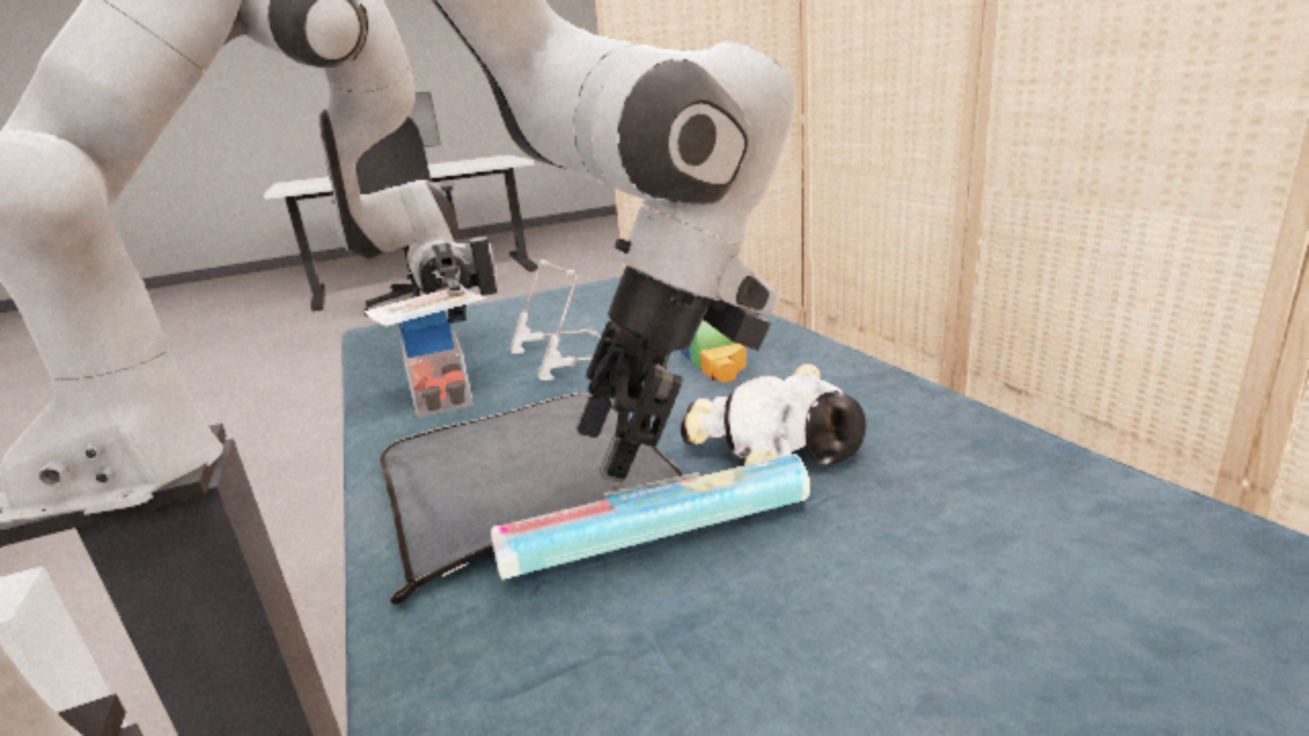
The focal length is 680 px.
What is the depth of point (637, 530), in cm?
60.1
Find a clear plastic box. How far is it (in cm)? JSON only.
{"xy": [430, 391], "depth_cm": 91.4}
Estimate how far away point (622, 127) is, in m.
0.42
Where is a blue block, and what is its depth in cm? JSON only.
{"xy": [428, 328], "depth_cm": 90.3}
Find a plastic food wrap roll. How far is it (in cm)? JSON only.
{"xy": [757, 489], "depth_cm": 62.8}
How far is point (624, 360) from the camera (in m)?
0.55
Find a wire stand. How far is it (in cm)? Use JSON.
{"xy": [551, 356], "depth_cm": 99.5}
